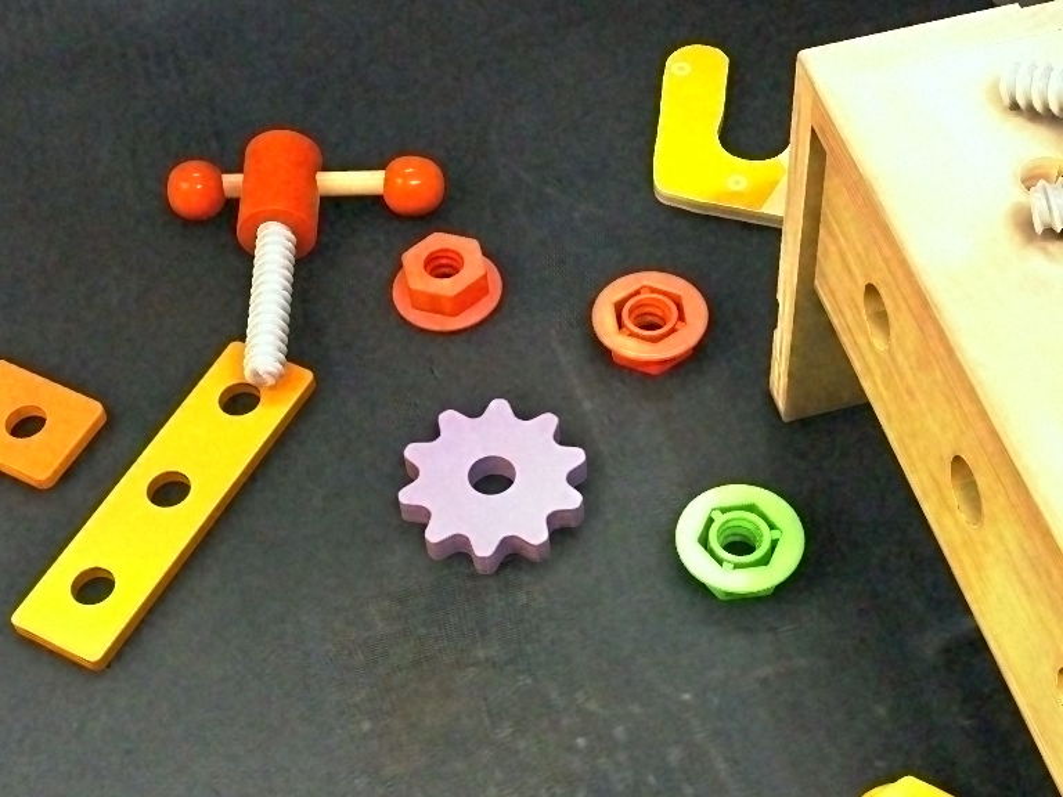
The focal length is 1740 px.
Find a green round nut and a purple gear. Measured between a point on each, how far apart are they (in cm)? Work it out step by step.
Green round nut: pixel (702, 554), depth ≈ 46.0 cm
Purple gear: pixel (541, 512), depth ≈ 47.5 cm
Gap across the image ≈ 4.4 cm
Depth gap = 47.5 - 46.0 = 1.5 cm
Straight-line distance = √(gap across the image² + depth gap²) = √(4.4² + 1.5²) = 4.6 cm
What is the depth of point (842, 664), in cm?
45.3
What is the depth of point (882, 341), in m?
0.419
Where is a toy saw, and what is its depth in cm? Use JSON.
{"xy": [748, 197], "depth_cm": 54.9}
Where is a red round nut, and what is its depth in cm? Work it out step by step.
Position in the image: (689, 324)
Edges: (623, 276), (679, 361)
Apparent span = √((679 - 623)² + (361 - 276)²) = 102 px
Actual span ≈ 3.1 cm
Depth = focal length × actual span / apparent span = 1740 × 3.1 / 102 = 52.9 cm
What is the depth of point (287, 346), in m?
0.530
